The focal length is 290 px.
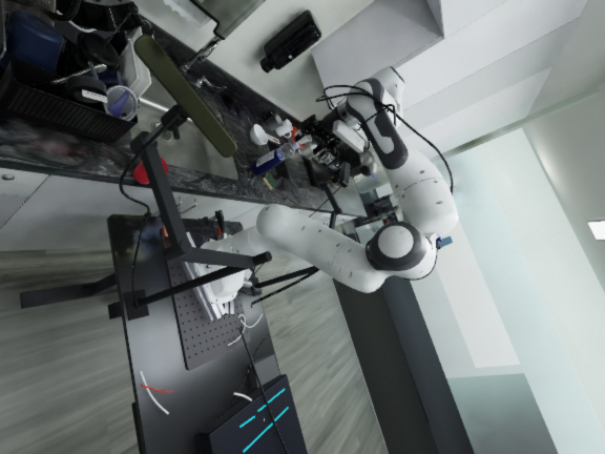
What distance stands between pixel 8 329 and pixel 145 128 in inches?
39.61

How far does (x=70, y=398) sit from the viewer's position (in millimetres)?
1194

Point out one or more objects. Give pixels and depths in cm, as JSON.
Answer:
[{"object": "blue dish soap bottle", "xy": [257, 170], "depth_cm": 144.6}]

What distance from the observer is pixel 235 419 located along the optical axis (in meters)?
0.872

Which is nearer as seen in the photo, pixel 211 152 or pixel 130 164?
pixel 130 164

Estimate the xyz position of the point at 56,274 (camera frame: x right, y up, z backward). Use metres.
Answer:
(-1.193, -0.231, -1.294)

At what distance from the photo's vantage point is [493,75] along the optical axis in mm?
1593

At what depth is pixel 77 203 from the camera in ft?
2.938

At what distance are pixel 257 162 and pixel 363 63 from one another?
0.648 meters

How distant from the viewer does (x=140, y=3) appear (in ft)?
3.123

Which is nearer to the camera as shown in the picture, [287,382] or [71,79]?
[71,79]

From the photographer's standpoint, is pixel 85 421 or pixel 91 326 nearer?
pixel 85 421

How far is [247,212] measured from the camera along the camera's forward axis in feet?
5.343

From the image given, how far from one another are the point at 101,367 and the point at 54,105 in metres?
1.283

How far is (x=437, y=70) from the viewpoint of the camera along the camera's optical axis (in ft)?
4.519

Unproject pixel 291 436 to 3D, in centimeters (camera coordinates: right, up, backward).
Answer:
(-4.7, -75.8, -105.4)

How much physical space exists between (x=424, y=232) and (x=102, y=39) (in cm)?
93.1

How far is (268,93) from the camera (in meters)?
1.642
